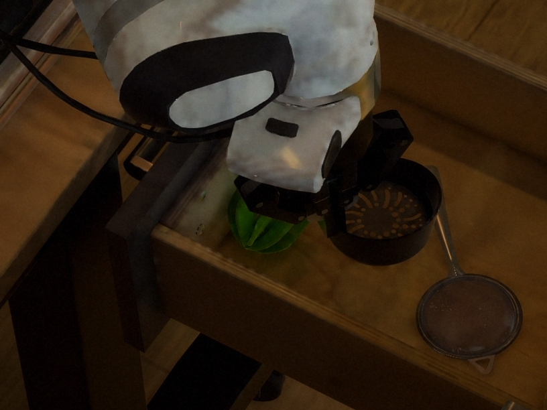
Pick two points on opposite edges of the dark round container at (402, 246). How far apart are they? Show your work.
True size ≈ 8.6 cm
Opposite edges: (358, 262), (429, 170)
Size in pixels = sqrt((429 - 358)^2 + (262 - 170)^2) = 116 px
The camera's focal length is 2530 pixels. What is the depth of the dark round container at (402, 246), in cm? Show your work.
Distance = focal length * true size / size in pixels = 2530 * 8.6 / 116 = 187.6 cm
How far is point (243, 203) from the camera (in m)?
1.86
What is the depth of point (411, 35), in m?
1.91
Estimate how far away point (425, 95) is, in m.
1.96
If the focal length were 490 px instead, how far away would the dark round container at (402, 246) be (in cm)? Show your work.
Distance = focal length * true size / size in pixels = 490 * 8.6 / 116 = 36.3 cm
